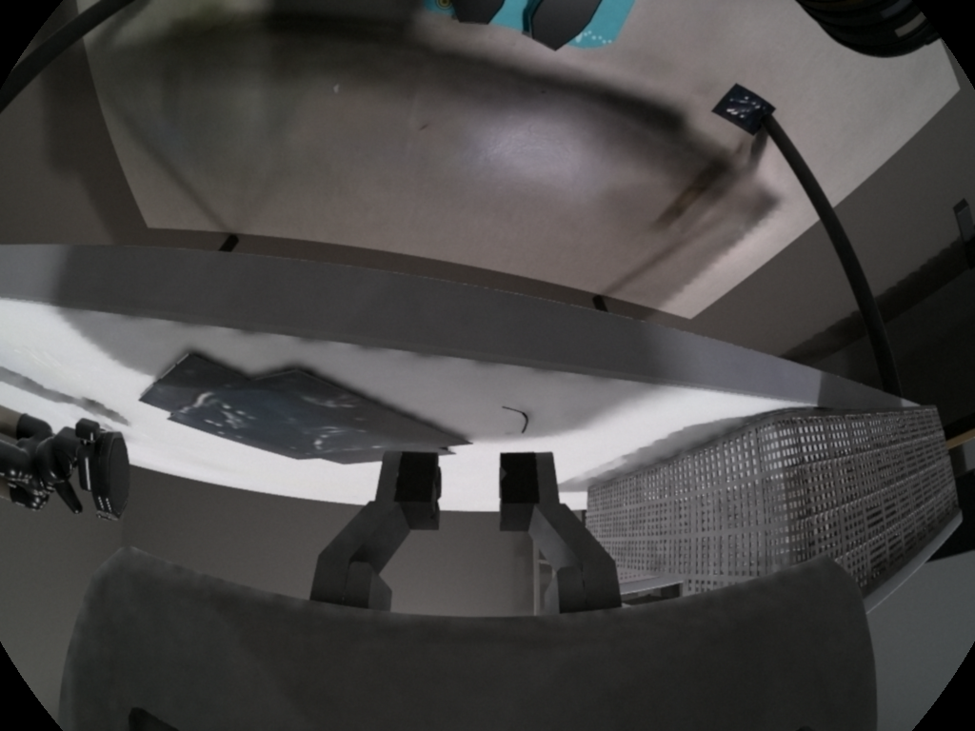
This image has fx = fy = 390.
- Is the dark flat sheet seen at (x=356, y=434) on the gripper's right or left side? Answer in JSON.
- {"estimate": "left"}
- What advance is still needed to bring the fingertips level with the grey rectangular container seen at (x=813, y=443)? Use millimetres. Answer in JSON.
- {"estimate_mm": 23}
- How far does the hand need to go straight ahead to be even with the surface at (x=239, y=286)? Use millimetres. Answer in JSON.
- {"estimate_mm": 23}
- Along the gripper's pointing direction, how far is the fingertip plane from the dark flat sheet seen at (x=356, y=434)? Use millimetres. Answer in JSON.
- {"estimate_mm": 47}
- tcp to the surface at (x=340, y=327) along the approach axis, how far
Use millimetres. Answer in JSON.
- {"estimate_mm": 19}
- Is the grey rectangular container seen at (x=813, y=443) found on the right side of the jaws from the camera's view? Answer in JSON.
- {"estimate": true}
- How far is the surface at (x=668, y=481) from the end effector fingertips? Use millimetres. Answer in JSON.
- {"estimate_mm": 202}
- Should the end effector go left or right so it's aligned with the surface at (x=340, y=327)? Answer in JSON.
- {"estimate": "left"}
